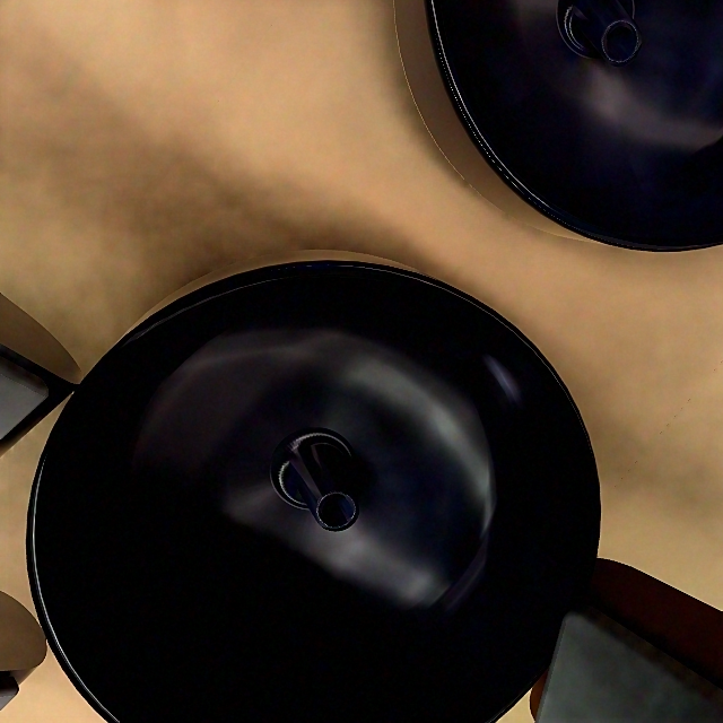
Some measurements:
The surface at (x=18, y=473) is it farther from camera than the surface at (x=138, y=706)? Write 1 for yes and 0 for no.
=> 1
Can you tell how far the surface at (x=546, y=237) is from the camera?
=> About 13.4 cm.
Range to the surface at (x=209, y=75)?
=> About 11.8 cm.
